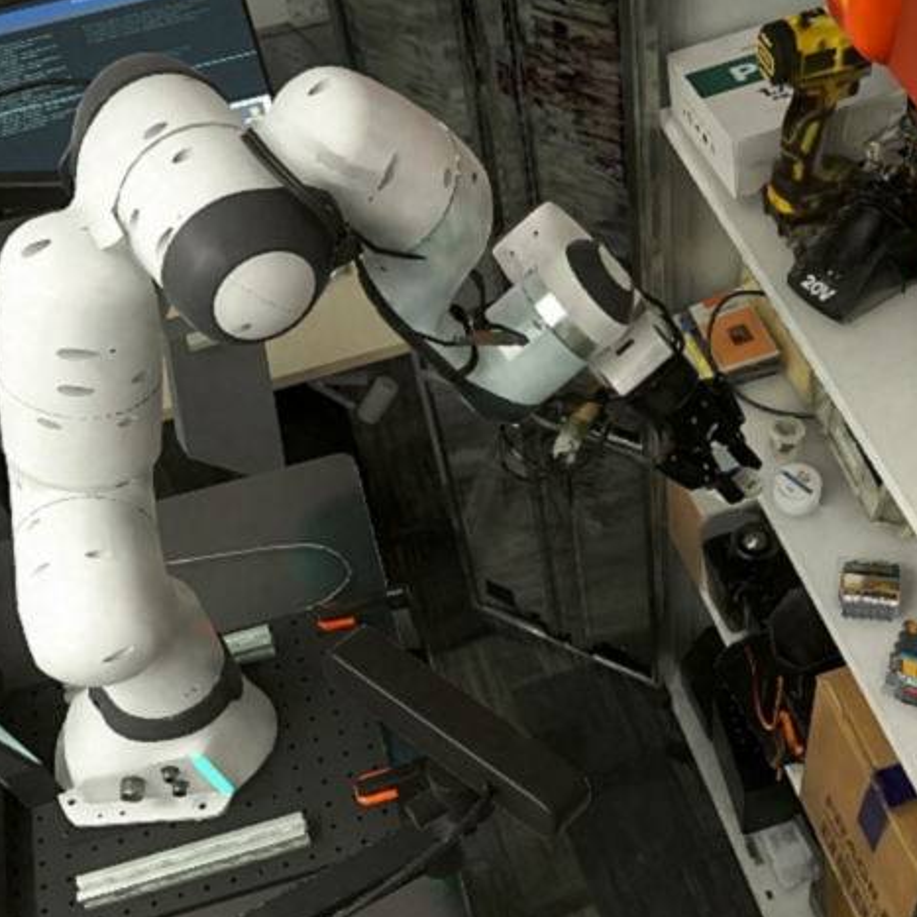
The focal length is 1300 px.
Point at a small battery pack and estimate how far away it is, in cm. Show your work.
Location: (864, 599)
Edge pixels: (834, 586), (906, 592)
Apparent size = √((906 - 834)² + (592 - 586)²) = 72 px
True size ≈ 7.8 cm
Depth = focal length × true size / apparent size = 1300 × 7.8 / 72 = 140.8 cm
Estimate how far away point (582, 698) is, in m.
2.659
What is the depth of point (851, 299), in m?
1.263
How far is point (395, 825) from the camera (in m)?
1.255
